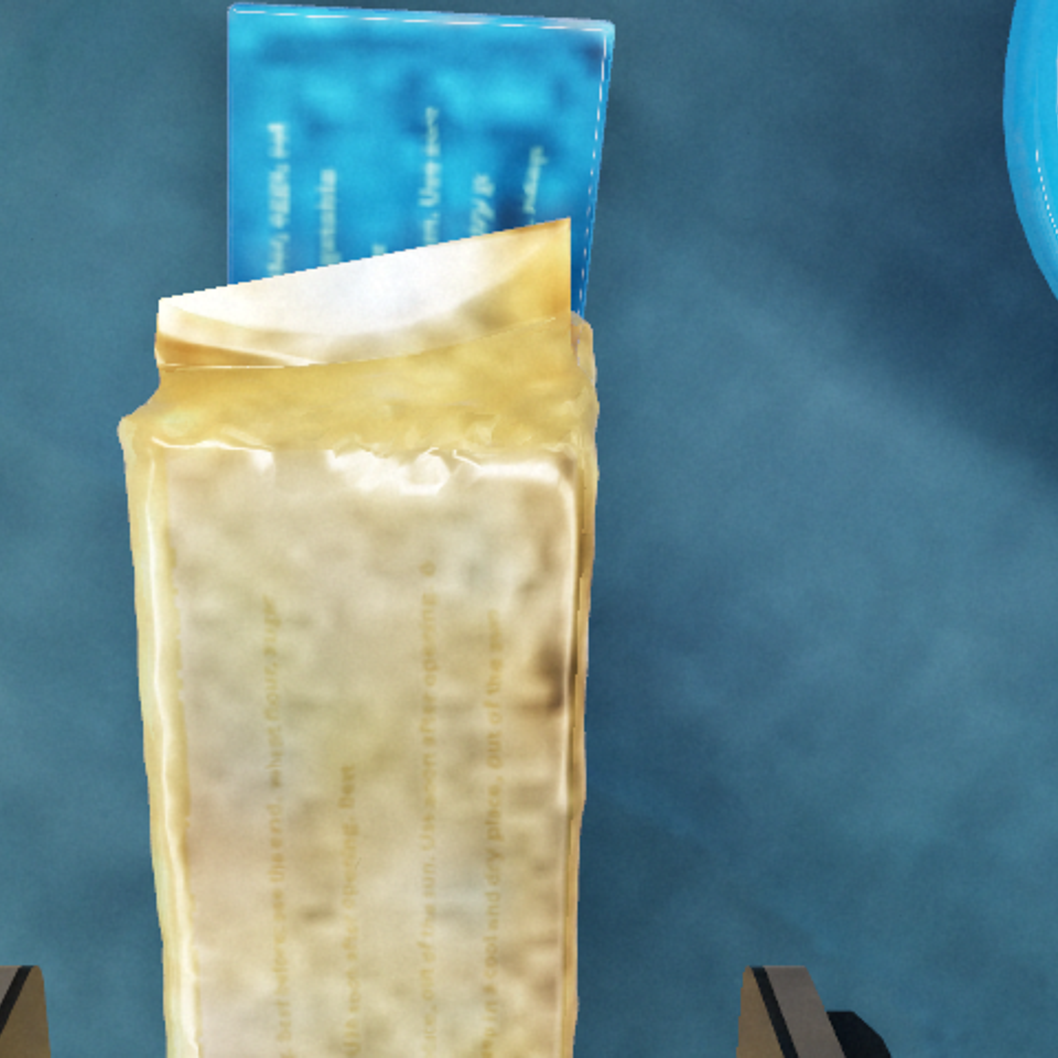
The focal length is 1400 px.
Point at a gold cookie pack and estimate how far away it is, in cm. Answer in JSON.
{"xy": [342, 602], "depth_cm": 16.6}
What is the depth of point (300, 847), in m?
0.18
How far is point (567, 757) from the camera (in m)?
0.17
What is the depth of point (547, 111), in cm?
18.9
